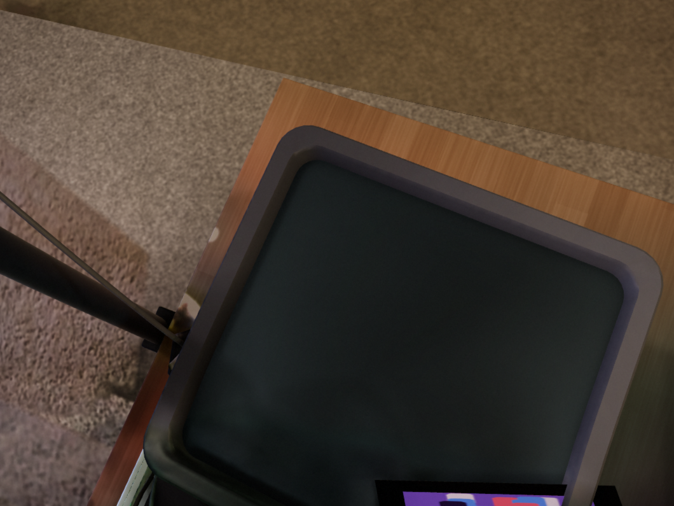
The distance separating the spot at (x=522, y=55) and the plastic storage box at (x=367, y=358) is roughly 1294 mm.
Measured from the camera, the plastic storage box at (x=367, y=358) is 626 mm away.
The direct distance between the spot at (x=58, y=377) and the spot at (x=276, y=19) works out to 971 mm.
